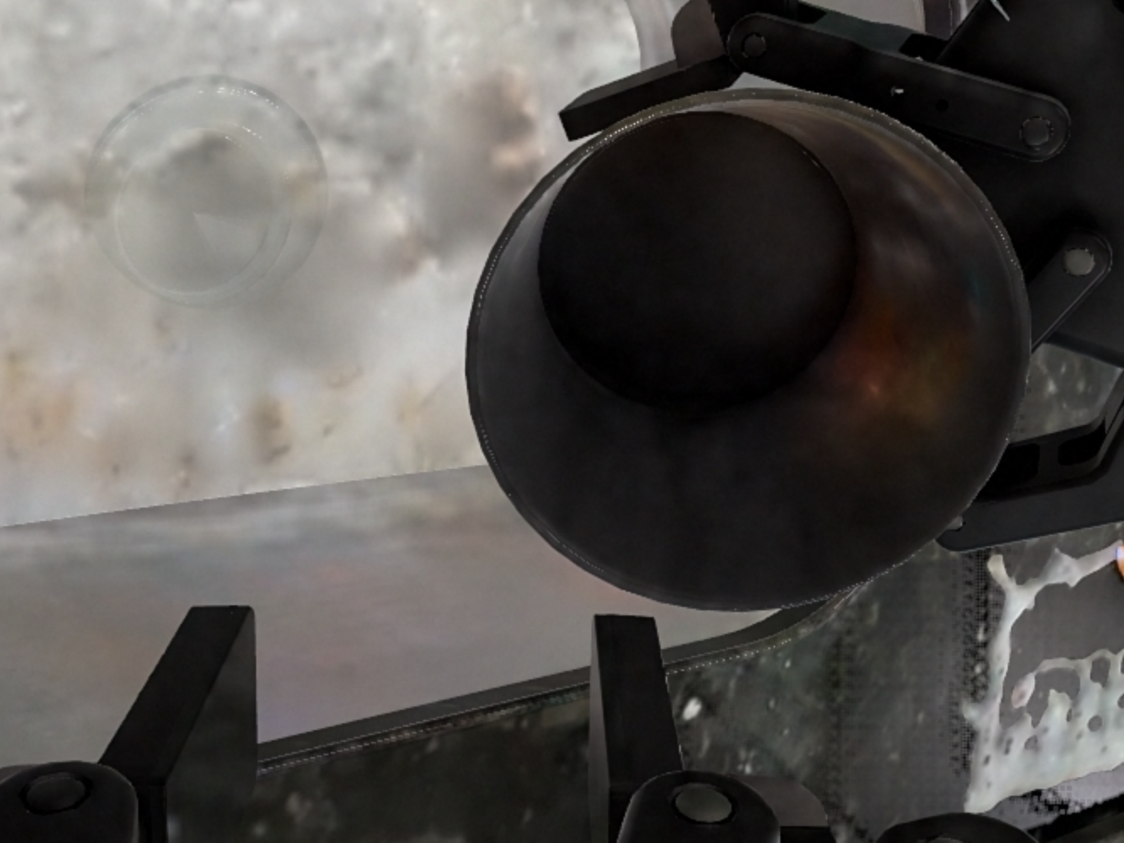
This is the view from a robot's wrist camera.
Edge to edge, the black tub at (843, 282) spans 10.0 centimetres.
